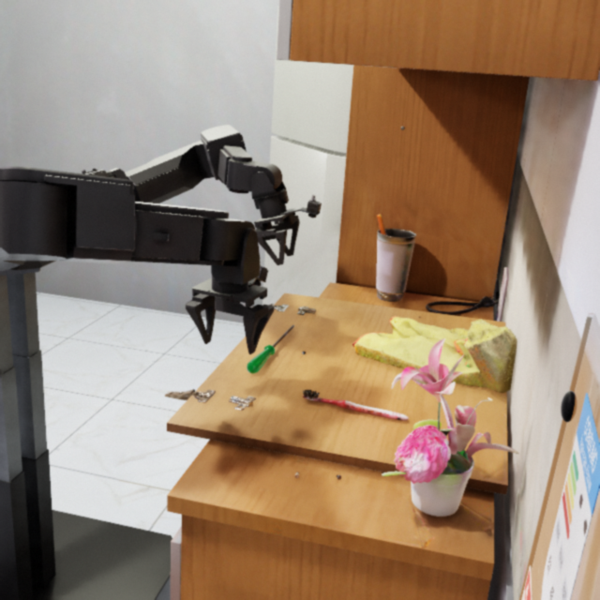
**i need the depth for the white tumbler @ 390,276
Give it in cm.**
Estimated at 173.9 cm.

**Tell me the distance between the camera and the spot at pixel 209,458. Give it in cm.**
I'd say 103.0 cm.

**How much distance separates the camera from the cabinet panel @ 287,17 (cm)?**
The cabinet panel @ 287,17 sits about 72.5 cm away.

